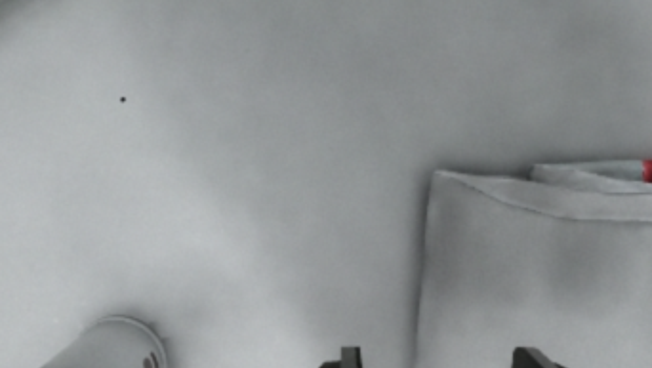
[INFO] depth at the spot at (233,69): 8.2 inches
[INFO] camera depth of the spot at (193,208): 8.3 inches
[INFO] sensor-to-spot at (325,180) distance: 8.2 inches
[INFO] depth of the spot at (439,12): 8.0 inches
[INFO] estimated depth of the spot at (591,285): 7.7 inches
